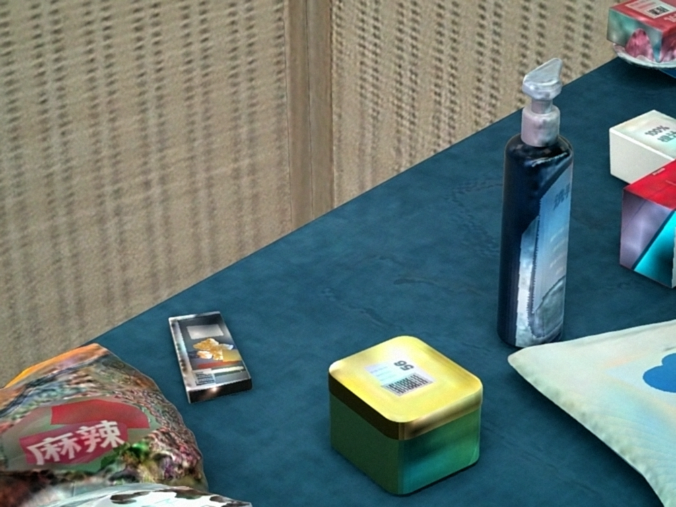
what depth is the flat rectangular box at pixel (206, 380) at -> 1.25 meters
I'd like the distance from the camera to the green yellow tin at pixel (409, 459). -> 1.14 meters
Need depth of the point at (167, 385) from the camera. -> 1.26 meters
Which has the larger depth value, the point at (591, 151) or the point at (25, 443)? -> the point at (591, 151)
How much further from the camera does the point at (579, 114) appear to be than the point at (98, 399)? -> 0.43 meters
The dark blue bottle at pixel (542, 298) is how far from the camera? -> 1.27 meters
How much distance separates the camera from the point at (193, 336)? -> 1.29 meters
